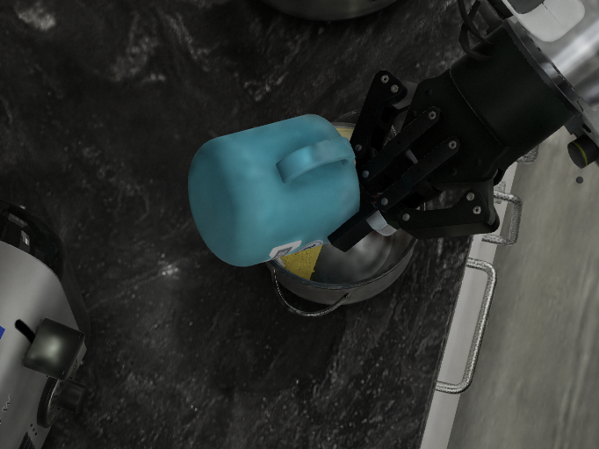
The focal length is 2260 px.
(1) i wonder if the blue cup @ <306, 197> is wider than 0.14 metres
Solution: No.
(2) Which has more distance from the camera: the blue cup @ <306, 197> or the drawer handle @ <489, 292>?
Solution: The drawer handle.
